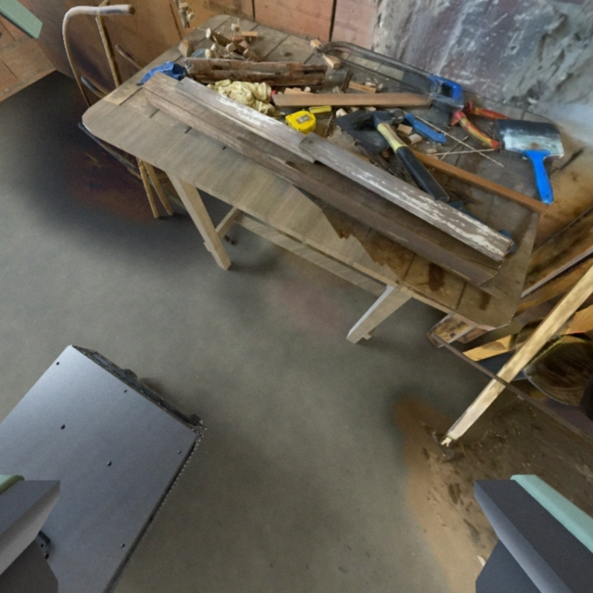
**Question:** please estimate depth for the hammer at (415, 167)
**Answer:** ~501 mm

**Question:** Which is the more faraway one, the weathered wooden strip at (350, 167) or the rough brown log at (261, 71)?
**Answer:** The rough brown log

**Question:** How far away from the viewer does the spot at pixel (387, 538) sit?
**Answer:** ~1123 mm

**Question:** closer to camera: the weathered board at (219, 130) or the spot at pixel (355, 67)?
**Answer:** The weathered board at (219, 130)

**Question:** Determine the distance from the spot at pixel (355, 67) to the weathered wooden strip at (350, 167).
**Answer:** ~449 mm

**Question:** For this image, determine the depth of the spot at pixel (299, 535).
**Answer:** ~1120 mm

**Question:** camera to the spot at pixel (246, 223) distance pls
**Answer:** ~1292 mm

**Question:** the depth at the spot at pixel (271, 351)?
**Answer:** ~1309 mm

